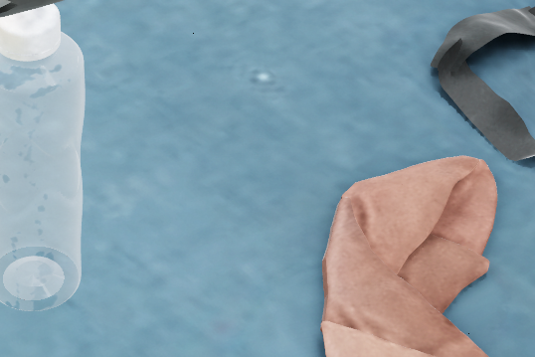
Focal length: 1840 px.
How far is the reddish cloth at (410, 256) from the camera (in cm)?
102.7
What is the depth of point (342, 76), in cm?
113.9
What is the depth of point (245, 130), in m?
1.097
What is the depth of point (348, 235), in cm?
101.7
